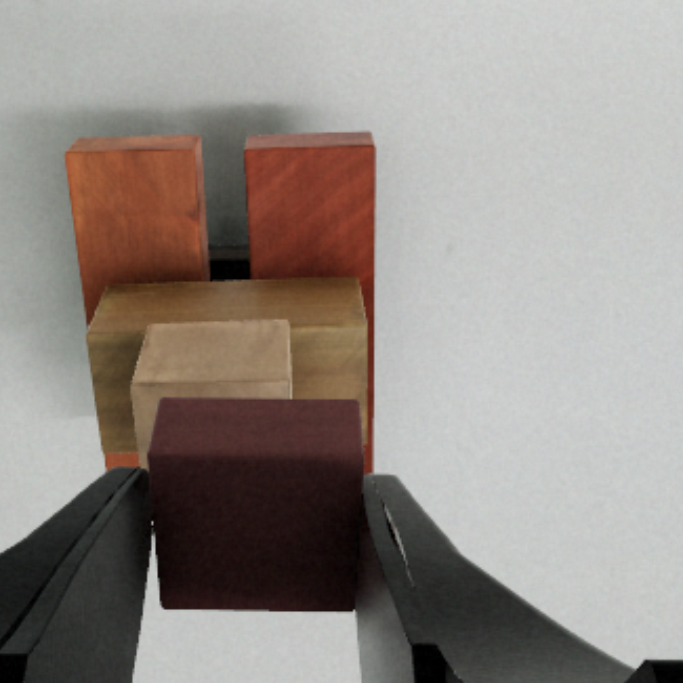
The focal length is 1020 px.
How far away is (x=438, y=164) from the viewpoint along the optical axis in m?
0.276

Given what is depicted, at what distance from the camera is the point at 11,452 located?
1.004 ft

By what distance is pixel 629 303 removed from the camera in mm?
295

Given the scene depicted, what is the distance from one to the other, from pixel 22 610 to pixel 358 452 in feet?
0.180

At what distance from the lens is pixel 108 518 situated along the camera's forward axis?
4.76 inches

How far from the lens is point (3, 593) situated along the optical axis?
0.315 ft

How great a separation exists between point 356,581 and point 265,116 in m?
0.155

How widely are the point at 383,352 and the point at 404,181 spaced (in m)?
0.050

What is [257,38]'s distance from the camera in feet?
0.858

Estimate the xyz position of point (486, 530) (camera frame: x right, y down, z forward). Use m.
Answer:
(0.046, 0.061, 0.324)

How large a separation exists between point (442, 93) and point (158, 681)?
0.216 meters

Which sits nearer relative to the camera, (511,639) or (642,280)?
(511,639)

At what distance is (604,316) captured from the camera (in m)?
0.296

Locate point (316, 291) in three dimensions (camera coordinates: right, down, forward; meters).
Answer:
(-0.006, -0.011, 0.231)

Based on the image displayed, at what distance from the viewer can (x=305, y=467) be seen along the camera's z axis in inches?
5.35
